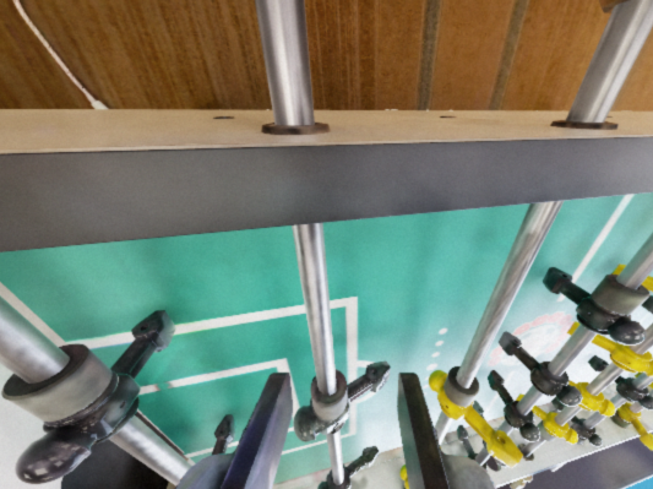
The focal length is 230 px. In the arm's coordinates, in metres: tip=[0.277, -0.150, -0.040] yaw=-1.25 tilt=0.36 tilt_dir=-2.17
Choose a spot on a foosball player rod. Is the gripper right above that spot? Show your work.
Foosball player rod: pixel (66, 400)
Going straight down, the gripper lands at: (328, 288)
Gap right in the picture ~ -0.148 m
Gap up in the picture ~ -0.040 m
Picture right, in the arm's axes = (cos(yaw), sin(yaw)) = (cos(-1.25), sin(-1.25)) = (0.315, -0.949)
Picture up, in the arm's axes = (-sin(yaw), cos(yaw)) = (0.949, 0.315)
Move = gap right * picture right + gap up * picture up = -0.148 * (0.315, -0.949) + (-0.040) * (0.949, 0.315) = (-0.085, 0.128) m
New position = tip + move = (0.277, -0.150) + (-0.085, 0.128) = (0.192, -0.022) m
Distance to move = sqrt((-0.085)**2 + 0.128**2) = 0.154 m
Lined up (within 0.02 m)? 0.154 >= 0.02, so no
